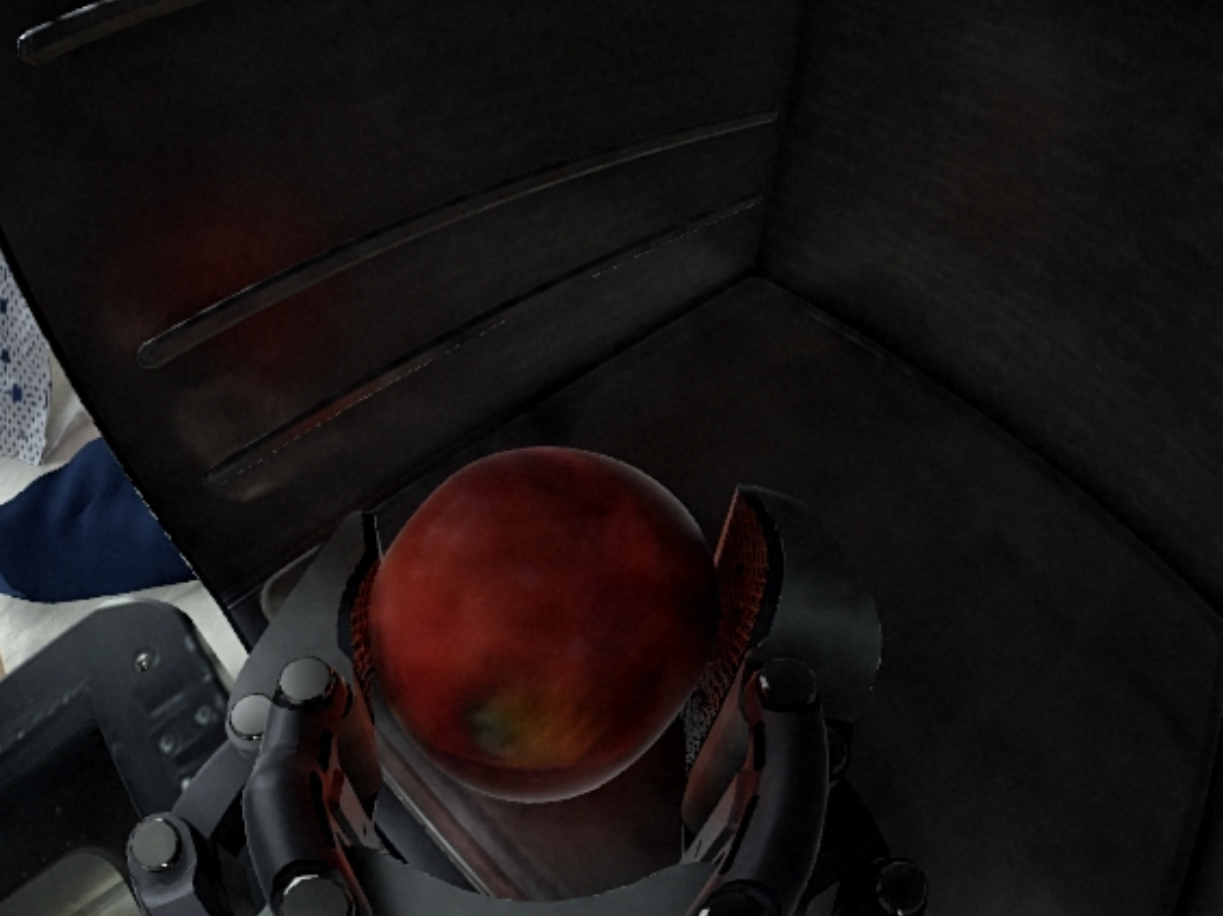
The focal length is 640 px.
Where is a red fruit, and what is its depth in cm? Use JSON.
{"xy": [496, 637], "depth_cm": 8.5}
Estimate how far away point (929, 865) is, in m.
0.113
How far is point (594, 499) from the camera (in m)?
0.094
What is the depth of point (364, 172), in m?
0.116
